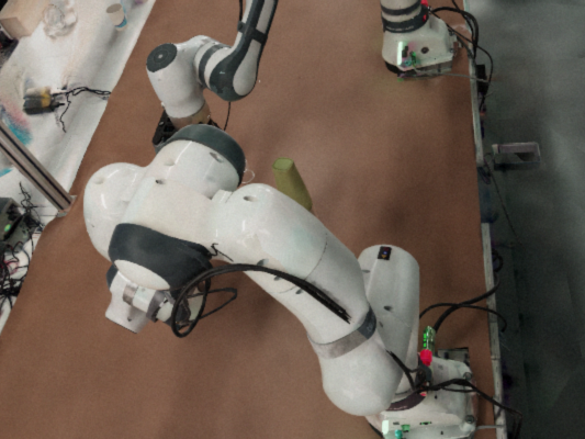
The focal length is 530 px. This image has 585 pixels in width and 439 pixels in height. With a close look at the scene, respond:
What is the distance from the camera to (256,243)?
58.9 cm

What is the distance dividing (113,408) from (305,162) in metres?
0.782

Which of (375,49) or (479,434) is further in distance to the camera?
(375,49)

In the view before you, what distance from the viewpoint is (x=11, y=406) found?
1.260 metres

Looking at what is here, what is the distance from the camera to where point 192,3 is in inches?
83.86

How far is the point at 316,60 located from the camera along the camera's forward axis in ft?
5.728

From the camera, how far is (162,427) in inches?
45.08

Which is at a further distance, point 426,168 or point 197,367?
point 426,168

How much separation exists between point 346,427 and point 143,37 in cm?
164.6

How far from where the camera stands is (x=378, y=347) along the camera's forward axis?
27.04 inches

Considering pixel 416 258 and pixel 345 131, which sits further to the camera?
pixel 345 131

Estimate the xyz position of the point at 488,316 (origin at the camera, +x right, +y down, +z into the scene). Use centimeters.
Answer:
(41.8, 20.7, 112.2)

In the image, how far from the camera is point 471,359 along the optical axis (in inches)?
41.68

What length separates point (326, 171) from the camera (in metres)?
1.457

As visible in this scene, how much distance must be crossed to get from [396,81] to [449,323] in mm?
794

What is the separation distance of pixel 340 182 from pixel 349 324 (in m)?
0.794

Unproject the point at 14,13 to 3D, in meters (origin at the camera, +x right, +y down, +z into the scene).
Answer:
(-1.145, -0.850, 2.240)

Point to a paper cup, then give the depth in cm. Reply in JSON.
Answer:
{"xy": [115, 13], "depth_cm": 208.6}
